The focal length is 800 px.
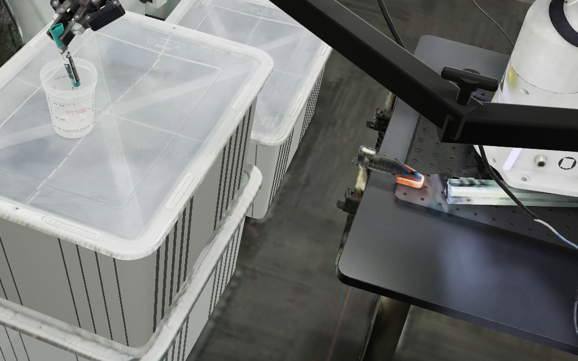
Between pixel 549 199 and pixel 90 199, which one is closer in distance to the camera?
pixel 549 199

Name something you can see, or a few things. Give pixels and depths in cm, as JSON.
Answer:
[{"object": "marker pen", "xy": [67, 62], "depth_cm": 127.5}]

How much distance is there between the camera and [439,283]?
1039 millimetres

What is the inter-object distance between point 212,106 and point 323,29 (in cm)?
86.3

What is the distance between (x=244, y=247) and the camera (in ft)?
6.644

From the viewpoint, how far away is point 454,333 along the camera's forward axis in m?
1.900

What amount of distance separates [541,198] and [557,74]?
0.646 ft

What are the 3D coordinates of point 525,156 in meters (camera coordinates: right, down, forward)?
(0.326, -0.033, 1.099)

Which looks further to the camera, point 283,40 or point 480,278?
point 283,40

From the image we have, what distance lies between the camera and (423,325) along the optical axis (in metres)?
1.908

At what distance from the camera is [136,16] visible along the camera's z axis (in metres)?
1.616

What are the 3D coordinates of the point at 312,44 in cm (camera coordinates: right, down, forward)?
(6.3, -36.6, 214.6)

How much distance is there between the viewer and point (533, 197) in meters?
1.127

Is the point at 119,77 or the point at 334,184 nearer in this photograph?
the point at 119,77

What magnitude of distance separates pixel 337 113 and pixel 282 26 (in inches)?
14.62

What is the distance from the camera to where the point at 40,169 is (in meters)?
1.306

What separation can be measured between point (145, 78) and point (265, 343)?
2.254 feet

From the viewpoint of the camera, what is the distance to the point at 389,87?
22.54 inches
